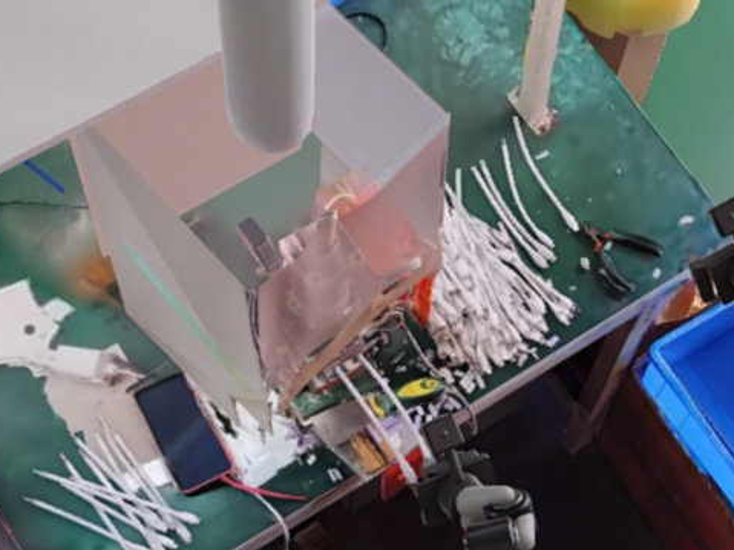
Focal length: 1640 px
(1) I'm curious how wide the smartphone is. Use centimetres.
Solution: 8 cm
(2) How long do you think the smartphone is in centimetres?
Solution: 16 cm
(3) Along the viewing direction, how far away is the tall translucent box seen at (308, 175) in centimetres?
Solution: 172 cm
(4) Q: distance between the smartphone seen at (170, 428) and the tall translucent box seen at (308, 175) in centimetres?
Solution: 61 cm
